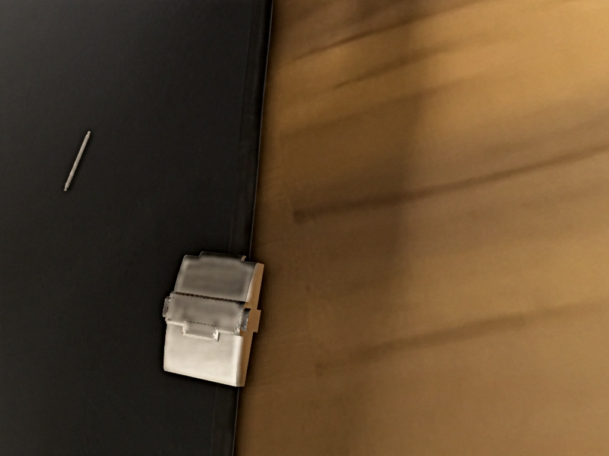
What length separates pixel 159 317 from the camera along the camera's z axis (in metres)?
0.157

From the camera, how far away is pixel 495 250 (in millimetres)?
125

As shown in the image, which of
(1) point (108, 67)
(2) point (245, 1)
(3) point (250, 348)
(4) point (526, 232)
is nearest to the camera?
(4) point (526, 232)

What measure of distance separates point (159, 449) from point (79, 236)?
2.62 inches

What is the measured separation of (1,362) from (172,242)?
7.0 cm

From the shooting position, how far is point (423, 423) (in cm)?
12.4

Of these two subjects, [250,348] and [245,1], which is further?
[245,1]

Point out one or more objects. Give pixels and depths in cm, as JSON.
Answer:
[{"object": "small silver watch component", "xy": [207, 291], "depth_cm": 14.5}]

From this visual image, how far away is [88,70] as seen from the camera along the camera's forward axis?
190mm

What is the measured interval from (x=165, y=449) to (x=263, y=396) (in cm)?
2.9

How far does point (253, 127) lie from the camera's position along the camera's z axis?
0.510 feet

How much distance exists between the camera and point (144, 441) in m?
0.151

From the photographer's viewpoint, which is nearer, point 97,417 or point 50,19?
point 97,417

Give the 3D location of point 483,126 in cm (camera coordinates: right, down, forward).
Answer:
(3.9, -2.2, 13.1)

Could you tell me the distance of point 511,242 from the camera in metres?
0.123

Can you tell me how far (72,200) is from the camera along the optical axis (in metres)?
0.181

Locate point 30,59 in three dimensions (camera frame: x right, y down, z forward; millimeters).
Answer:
(-93, -57, 205)

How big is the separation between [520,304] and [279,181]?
0.213ft
